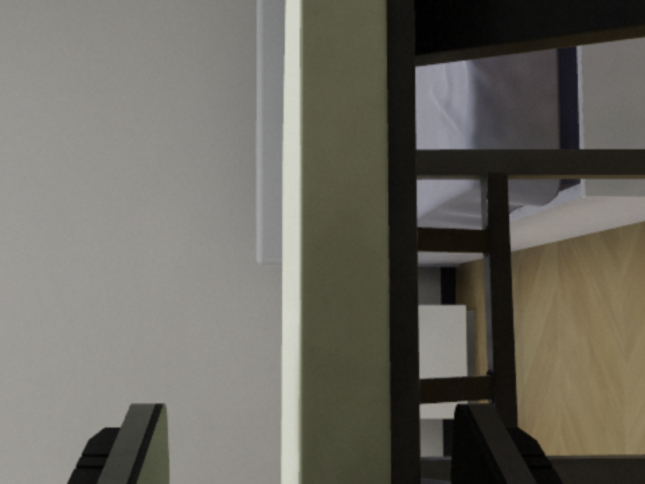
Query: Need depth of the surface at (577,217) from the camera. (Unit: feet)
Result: 5.3 ft.
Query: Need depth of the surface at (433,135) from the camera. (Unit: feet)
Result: 4.9 ft.
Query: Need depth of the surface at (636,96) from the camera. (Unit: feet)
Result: 4.1 ft.
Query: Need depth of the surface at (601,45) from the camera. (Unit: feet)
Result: 4.1 ft.
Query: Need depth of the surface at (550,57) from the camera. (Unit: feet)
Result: 4.2 ft.
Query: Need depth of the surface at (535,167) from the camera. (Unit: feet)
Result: 3.0 ft.
